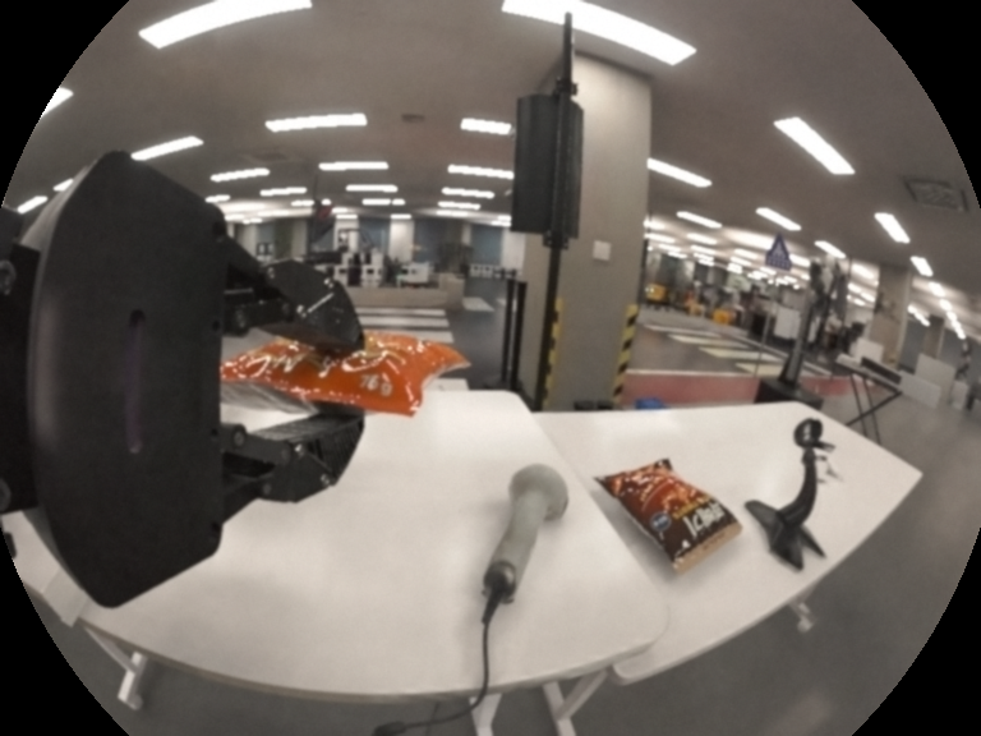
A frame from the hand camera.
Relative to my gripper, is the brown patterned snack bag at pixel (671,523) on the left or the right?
The answer is right.
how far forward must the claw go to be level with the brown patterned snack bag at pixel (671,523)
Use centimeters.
Approximately 21.3 cm.
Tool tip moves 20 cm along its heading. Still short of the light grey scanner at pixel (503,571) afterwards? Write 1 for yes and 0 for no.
0
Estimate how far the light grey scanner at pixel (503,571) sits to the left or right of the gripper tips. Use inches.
That's 3.5 in right.
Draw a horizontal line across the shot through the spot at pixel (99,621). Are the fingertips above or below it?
The fingertips appear above the spot at pixel (99,621) in the shot.
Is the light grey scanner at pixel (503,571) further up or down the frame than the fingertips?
The light grey scanner at pixel (503,571) is further down in the frame.
